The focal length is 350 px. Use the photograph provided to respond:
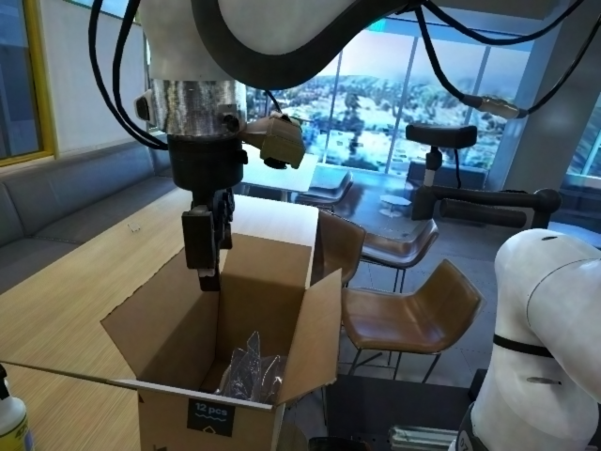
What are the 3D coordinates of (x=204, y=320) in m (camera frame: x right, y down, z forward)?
(-0.210, 0.208, 0.756)

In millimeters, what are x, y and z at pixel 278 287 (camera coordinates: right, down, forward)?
(-51, 143, 803)

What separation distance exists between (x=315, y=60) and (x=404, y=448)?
62.9 cm

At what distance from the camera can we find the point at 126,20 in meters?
0.246

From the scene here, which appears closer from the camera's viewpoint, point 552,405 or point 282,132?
point 282,132

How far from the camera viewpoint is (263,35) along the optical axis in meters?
0.197

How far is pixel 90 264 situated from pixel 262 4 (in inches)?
51.85

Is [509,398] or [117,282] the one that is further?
[117,282]

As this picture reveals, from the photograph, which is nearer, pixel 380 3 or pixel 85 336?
pixel 380 3

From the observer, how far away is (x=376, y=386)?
0.733 m

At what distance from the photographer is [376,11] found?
203 mm

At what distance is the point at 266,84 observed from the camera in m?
0.227

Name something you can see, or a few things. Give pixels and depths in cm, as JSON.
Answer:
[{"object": "clear plastic packaging", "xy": [250, 371], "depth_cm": 57.9}, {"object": "brown seat", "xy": [416, 253], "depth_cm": 222.7}]

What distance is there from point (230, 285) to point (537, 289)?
2.030 ft

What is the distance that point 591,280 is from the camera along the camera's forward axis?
309mm

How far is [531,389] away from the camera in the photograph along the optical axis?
377mm

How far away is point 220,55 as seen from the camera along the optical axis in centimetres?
22.0

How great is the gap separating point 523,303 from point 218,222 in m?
0.343
